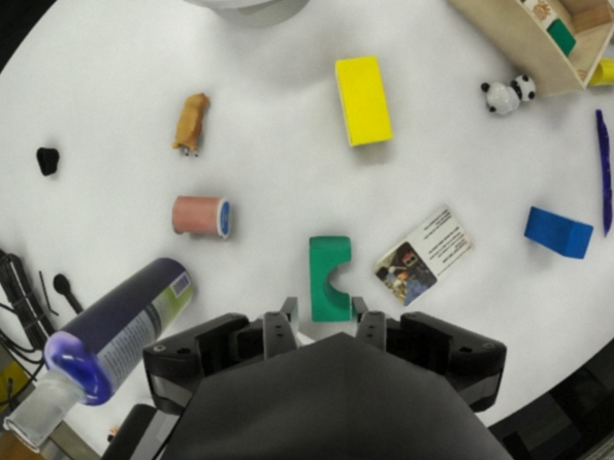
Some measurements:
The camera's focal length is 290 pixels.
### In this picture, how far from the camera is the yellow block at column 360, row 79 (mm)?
172 millimetres or so.

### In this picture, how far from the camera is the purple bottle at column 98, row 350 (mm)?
122 millimetres or so.

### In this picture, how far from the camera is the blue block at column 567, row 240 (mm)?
163 millimetres or so.

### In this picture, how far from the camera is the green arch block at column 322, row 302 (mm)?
213 millimetres or so.

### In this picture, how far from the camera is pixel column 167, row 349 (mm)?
93 millimetres or so.

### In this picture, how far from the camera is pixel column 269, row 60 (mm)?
198 millimetres or so.

